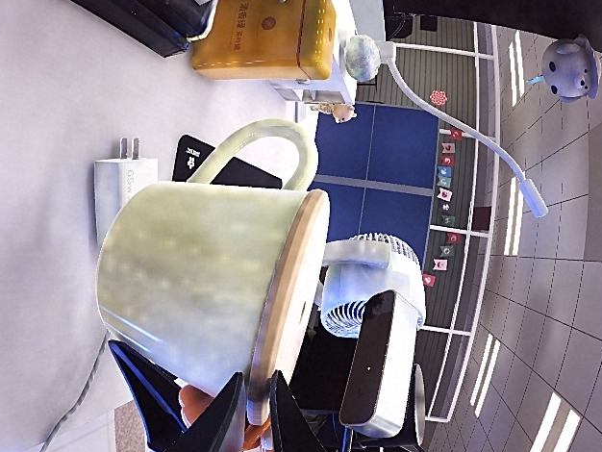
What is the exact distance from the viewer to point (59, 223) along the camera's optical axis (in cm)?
19.3

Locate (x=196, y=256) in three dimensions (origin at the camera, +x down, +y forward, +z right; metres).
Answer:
(0.010, 0.108, -0.034)

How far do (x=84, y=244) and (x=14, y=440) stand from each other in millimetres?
159

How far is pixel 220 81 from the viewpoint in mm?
364

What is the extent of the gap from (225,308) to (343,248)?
505 mm

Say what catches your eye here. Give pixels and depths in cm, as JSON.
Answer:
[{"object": "wooden mug lid", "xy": [304, 255], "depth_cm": 10.4}, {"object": "purple toy", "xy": [577, 61], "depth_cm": 24.1}]

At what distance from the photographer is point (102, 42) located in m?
0.195

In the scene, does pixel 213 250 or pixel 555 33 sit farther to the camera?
pixel 555 33

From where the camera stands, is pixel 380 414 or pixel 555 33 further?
pixel 555 33

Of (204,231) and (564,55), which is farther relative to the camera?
(564,55)

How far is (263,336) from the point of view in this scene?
93mm

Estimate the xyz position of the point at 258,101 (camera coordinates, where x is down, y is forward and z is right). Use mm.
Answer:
(-178, 470, -61)

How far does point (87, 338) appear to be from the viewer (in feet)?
0.740

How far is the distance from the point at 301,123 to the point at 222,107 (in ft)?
1.065

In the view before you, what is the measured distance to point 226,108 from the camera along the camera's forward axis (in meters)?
0.389

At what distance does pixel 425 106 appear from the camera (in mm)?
499

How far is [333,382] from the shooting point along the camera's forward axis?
0.178 m

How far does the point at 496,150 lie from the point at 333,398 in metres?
0.453
